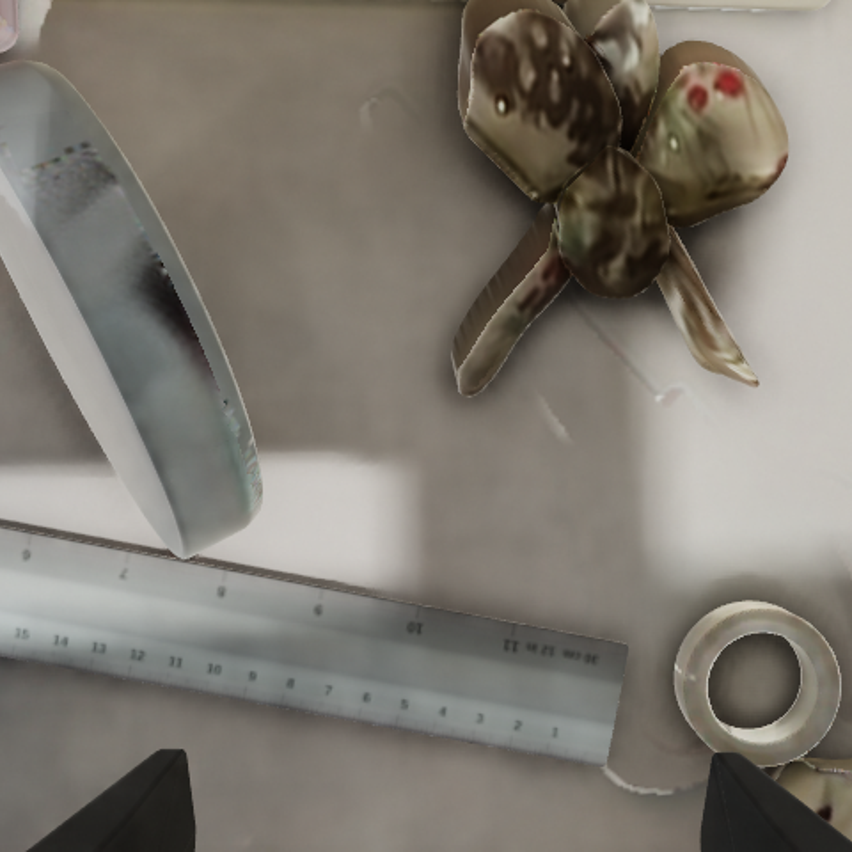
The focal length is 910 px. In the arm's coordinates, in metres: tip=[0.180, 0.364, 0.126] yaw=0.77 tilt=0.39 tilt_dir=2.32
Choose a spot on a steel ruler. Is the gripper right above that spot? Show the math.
Steel ruler: at (373, 646)
Where the gripper would land: (446, 586)
Offset right in the picture ≈ -0.019 m
Offset up in the picture ≈ -0.015 m
Picture right, in the arm's axes = (cos(yaw), sin(yaw)) = (cos(0.77), sin(0.77)) = (0.718, 0.696)
Picture up, in the arm's axes = (-sin(yaw), cos(yaw)) = (-0.696, 0.718)
Move = offset right · picture right + offset up · picture up = -0.019 · (0.718, 0.696) + (-0.015) · (-0.696, 0.718) = (-0.003, -0.024) m
Target = tip + move = (0.180, 0.364) + (-0.003, -0.024) = (0.177, 0.340) m
Distance to move = √((-0.003)² + (-0.024)²) = 0.024 m
Lined up (within 0.02 m)? 0.024 ≥ 0.02, so no
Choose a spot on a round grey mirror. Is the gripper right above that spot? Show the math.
Round grey mirror: at (77, 181)
Where the gripper would land: (446, 586)
Offset right in the picture ≈ -0.059 m
Offset up in the picture ≈ 0.080 m
Picture right, in the arm's axes = (cos(yaw), sin(yaw)) = (cos(0.77), sin(0.77)) = (0.718, 0.696)
Picture up, in the arm's axes = (-sin(yaw), cos(yaw)) = (-0.696, 0.718)
Move = offset right · picture right + offset up · picture up = -0.059 · (0.718, 0.696) + 0.080 · (-0.696, 0.718) = (-0.098, 0.016) m
Target = tip + move = (0.180, 0.364) + (-0.098, 0.016) = (0.082, 0.380) m
Distance to move = √((-0.098)² + 0.016²) = 0.099 m
Lined up (within 0.02 m)? 0.099 ≥ 0.02, so no
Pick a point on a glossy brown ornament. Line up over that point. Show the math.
Glossy brown ornament: at (719, 151)
Where the gripper would land: (446, 586)
Offset right in the picture ≈ 0.069 m
Offset up in the picture ≈ 0.114 m
Picture right, in the arm's axes = (cos(yaw), sin(yaw)) = (cos(0.77), sin(0.77)) = (0.718, 0.696)
Picture up, in the arm's axes = (-sin(yaw), cos(yaw)) = (-0.696, 0.718)
Move = offset right · picture right + offset up · picture up = 0.069 · (0.718, 0.696) + 0.114 · (-0.696, 0.718) = (-0.030, 0.130) m
Target = tip + move = (0.180, 0.364) + (-0.030, 0.130) = (0.150, 0.494) m
Distance to move = √((-0.030)² + 0.130²) = 0.133 m
Lined up before moving (within 0.02 m)? 0.133 ≥ 0.02, so no
